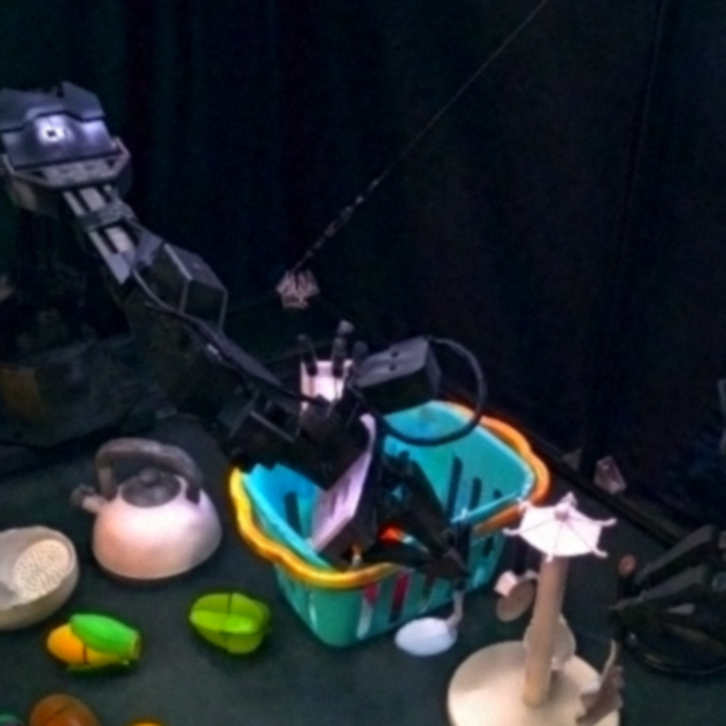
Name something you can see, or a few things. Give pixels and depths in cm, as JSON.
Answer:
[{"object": "green toy star fruit", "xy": [243, 620], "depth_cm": 81.7}]

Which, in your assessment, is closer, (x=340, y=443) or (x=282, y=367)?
(x=340, y=443)

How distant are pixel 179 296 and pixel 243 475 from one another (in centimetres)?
24.3

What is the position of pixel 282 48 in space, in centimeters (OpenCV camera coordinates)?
(-10.9, -42.4, 129.8)

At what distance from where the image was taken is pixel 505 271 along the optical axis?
1081mm

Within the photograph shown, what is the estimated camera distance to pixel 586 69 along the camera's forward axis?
35.71 inches

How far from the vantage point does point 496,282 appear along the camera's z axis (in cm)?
109.8

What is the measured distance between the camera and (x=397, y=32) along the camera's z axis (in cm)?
112.1

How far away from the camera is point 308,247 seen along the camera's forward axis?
1428 mm

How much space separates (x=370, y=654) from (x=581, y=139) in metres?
0.53

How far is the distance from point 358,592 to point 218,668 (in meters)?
0.15

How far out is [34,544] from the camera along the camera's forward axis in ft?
3.01

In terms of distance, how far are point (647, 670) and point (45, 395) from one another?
691 mm

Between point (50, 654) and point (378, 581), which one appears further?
point (50, 654)

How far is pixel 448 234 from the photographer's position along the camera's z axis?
1.15m

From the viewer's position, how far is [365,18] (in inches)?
45.78

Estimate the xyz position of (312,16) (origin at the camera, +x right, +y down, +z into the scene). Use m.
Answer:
(-0.066, -0.450, 1.254)

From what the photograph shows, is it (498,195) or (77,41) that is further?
(77,41)
